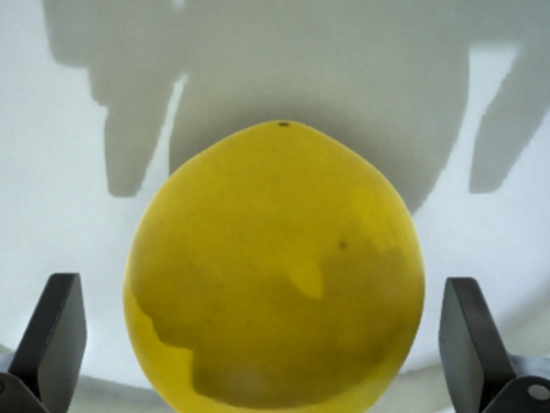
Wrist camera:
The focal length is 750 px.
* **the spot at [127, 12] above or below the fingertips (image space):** Above.
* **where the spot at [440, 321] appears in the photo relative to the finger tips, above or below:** Below.
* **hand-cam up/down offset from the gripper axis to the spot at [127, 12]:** Up 6.4 cm.
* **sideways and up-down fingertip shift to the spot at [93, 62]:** Left 4.1 cm, up 5.2 cm.
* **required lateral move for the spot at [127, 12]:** Left.
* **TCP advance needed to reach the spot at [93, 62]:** 1.4 cm.
